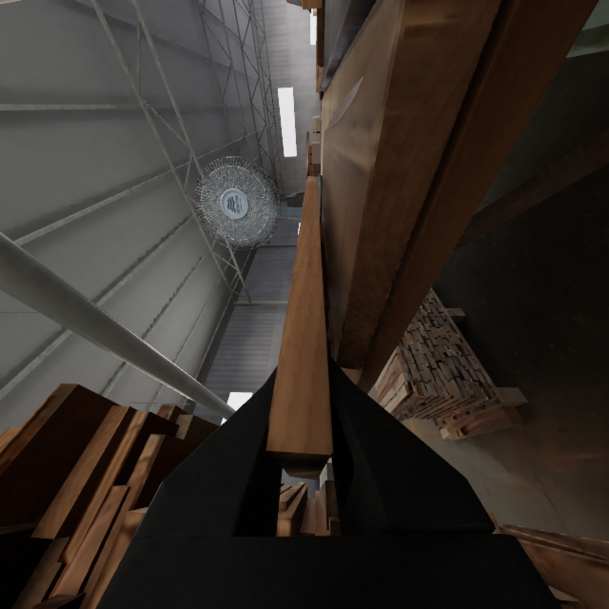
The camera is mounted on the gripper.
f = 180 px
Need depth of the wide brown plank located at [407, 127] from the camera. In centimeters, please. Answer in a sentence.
The depth is 5.6 cm.

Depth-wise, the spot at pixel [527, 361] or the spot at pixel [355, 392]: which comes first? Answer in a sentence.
Pretty sure it's the spot at pixel [355, 392].

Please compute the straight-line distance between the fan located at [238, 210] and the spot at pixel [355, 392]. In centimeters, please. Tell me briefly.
approx 82.3 cm

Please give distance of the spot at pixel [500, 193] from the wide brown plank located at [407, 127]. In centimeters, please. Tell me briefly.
roughly 137.5 cm

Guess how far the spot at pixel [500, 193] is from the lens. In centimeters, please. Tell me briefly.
About 91.3 cm.

